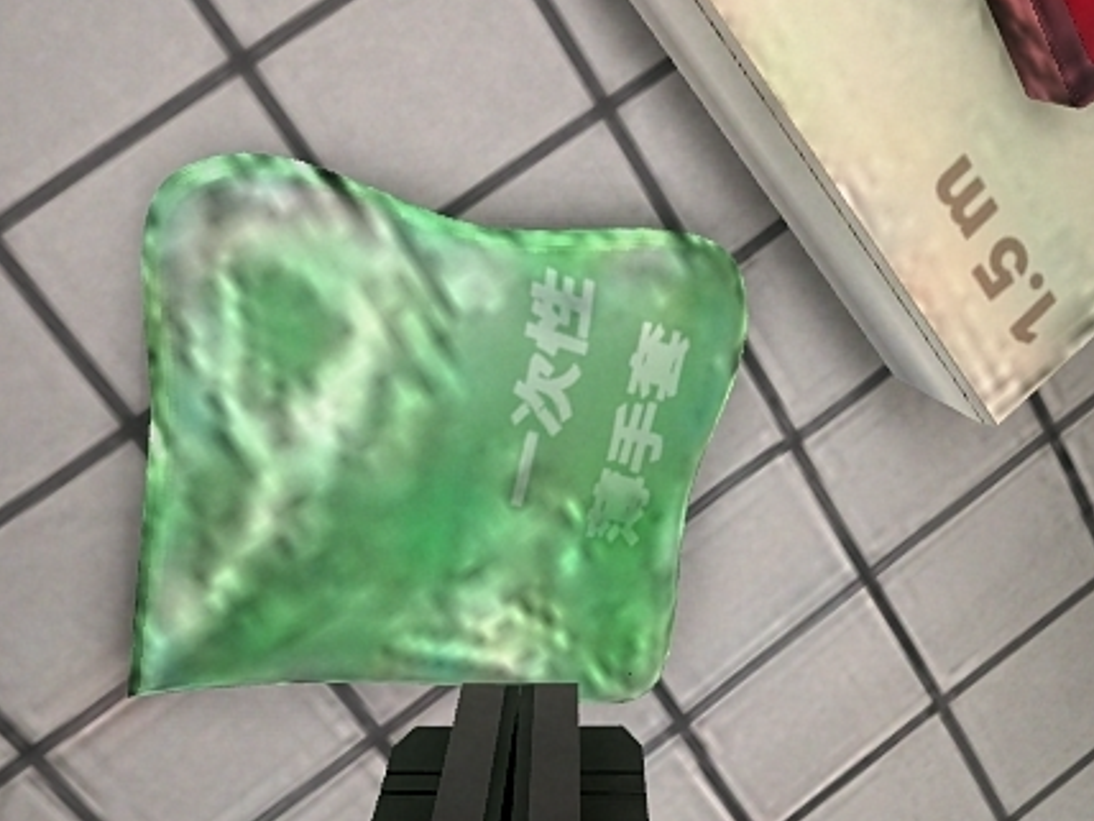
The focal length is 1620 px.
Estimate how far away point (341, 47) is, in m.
0.26
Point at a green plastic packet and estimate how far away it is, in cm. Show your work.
Location: (553, 390)
Endpoints: (151, 424), (710, 441)
Apparent size = √((710 − 151)² + (441 − 424)²) = 559 px
Actual size ≈ 9.6 cm
Depth = focal length × actual size / apparent size = 1620 × 9.6 / 559 = 27.8 cm
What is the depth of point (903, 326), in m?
0.28
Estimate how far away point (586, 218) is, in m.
0.28
